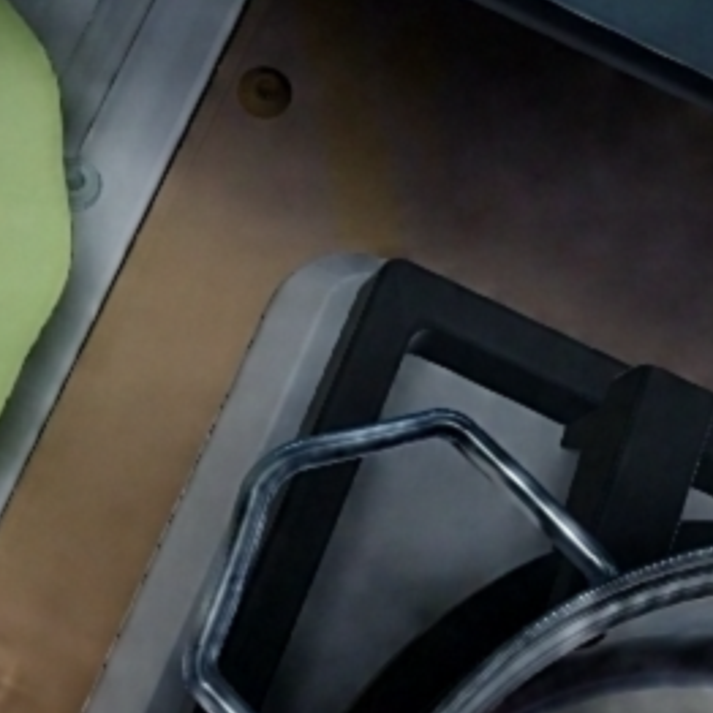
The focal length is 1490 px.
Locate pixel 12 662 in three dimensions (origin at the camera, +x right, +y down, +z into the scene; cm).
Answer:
(-4.0, 3.6, 17.1)

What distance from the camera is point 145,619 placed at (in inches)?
6.62

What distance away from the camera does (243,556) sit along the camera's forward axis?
12.5cm

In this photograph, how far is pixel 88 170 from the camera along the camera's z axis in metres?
0.187

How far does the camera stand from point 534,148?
20.8 cm

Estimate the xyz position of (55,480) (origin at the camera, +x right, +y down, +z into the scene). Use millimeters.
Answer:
(-37, 15, 178)

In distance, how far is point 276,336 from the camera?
7.13 inches

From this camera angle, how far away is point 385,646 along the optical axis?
0.559 ft

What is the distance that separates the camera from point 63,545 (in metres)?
0.176

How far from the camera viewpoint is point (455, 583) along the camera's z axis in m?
0.174

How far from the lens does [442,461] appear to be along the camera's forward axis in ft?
0.584
